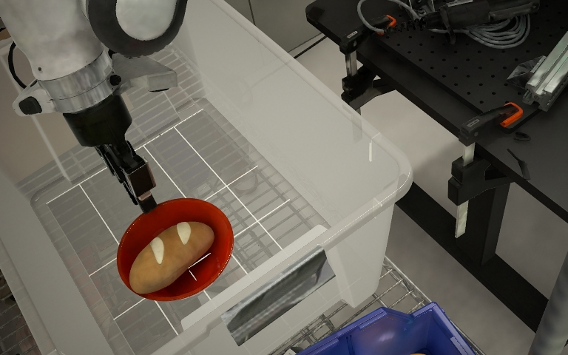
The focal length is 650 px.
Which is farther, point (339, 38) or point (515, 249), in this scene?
point (515, 249)

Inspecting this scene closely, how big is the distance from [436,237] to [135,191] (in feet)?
3.212

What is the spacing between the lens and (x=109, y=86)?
0.780 m

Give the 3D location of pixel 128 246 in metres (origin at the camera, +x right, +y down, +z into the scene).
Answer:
(-0.214, 0.095, 0.887)

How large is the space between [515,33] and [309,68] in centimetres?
117.2

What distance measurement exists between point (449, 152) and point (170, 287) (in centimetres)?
117.7

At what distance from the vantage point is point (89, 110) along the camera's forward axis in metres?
0.790

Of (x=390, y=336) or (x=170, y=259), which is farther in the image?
(x=170, y=259)

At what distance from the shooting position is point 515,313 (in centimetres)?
148.2

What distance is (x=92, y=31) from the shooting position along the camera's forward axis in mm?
760

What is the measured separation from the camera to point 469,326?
5.039 ft

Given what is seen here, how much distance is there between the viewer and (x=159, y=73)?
0.789 meters

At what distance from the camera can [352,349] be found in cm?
70.4

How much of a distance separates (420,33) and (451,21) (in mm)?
63

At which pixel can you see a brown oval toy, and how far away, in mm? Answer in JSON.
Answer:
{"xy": [146, 275], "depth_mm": 814}

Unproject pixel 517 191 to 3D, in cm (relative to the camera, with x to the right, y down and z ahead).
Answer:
(63.0, 3.9, 174.1)

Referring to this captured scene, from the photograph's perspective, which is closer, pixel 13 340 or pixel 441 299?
pixel 441 299

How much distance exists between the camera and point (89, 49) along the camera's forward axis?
29.65 inches
